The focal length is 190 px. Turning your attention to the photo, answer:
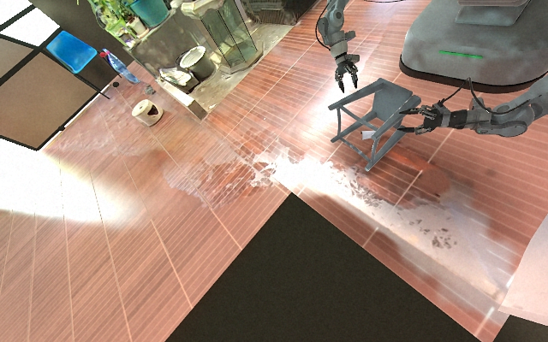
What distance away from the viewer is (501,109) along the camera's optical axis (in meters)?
0.59

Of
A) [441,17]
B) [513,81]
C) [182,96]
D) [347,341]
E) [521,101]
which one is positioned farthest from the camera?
[182,96]

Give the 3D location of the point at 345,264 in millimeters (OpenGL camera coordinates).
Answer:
(321, -421, -837)

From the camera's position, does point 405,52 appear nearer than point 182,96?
Yes

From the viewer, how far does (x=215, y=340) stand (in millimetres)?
898

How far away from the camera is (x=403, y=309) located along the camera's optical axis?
27.84 inches

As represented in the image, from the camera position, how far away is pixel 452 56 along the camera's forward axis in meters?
0.85

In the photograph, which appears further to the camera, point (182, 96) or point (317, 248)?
point (182, 96)

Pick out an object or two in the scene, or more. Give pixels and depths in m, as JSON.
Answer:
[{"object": "dark bucket", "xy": [197, 66], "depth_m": 1.846}, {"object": "blue-grey stool", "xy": [390, 106], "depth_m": 0.943}]

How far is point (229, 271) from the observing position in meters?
1.02

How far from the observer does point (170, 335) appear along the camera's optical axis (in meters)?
0.99

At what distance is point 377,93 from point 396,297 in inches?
36.53

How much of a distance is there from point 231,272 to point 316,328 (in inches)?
19.00

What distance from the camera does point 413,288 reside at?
722 mm

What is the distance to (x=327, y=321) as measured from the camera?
2.542ft

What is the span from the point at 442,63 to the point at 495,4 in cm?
23.7

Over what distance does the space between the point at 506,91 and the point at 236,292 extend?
1579mm

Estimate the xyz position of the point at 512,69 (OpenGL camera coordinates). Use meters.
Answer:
(0.970, 0.413, -0.758)
